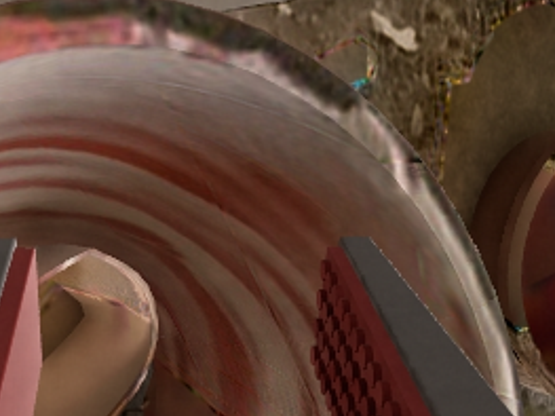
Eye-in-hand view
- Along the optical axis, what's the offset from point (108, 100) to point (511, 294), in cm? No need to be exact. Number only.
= 26
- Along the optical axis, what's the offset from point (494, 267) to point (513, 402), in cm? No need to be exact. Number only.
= -23
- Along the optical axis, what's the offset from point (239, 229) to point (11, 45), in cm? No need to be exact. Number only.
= -10
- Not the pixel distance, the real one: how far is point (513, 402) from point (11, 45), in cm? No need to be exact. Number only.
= 20
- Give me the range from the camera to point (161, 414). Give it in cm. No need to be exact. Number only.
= 38
